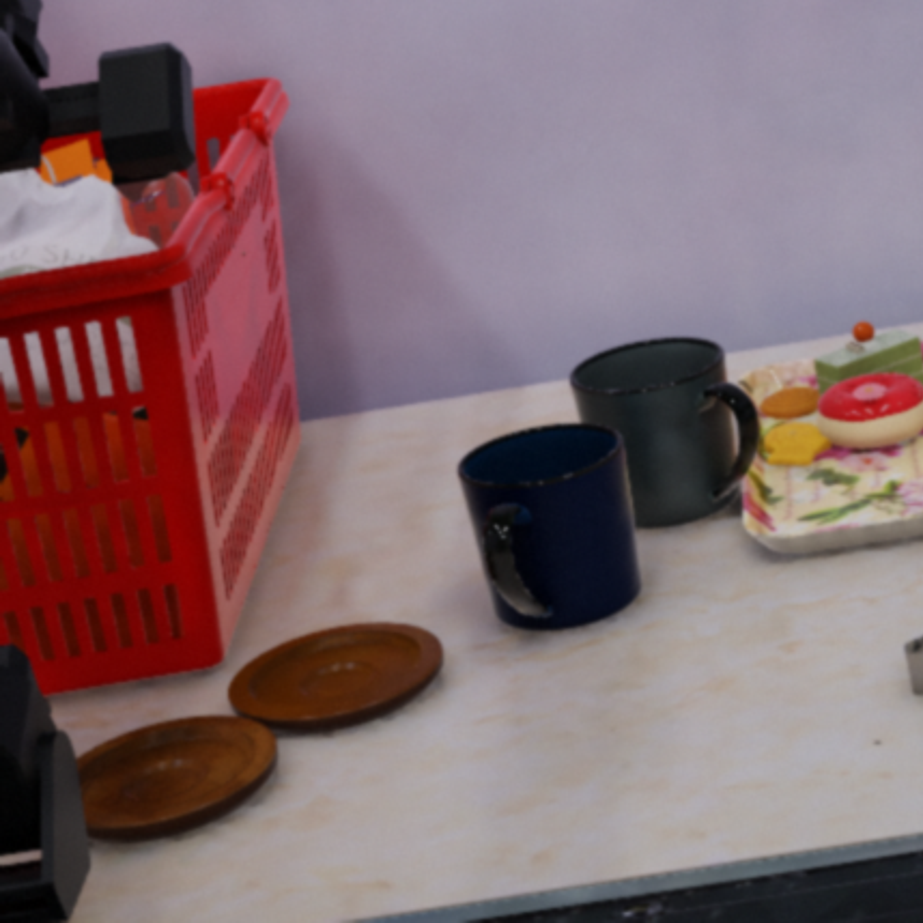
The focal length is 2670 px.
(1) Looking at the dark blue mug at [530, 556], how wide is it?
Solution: 0.09 m
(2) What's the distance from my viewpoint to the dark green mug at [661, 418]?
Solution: 1.51 m
